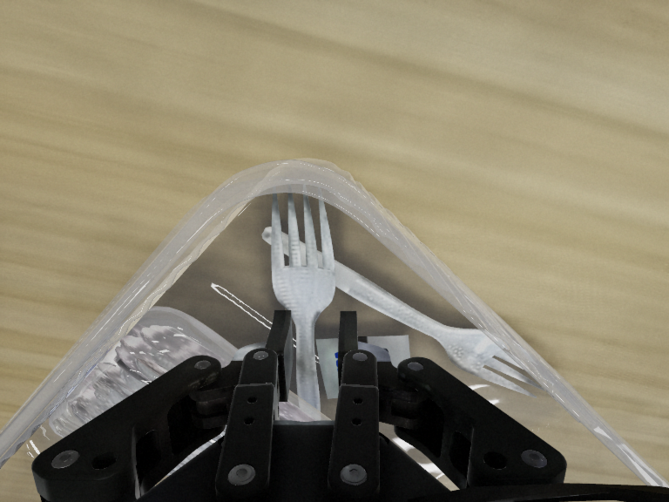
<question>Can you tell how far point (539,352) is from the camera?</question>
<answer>8.9 inches</answer>
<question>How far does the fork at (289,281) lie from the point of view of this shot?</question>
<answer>7.7 inches</answer>
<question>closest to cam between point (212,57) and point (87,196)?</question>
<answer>point (212,57)</answer>
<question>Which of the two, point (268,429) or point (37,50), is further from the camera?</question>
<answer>point (37,50)</answer>
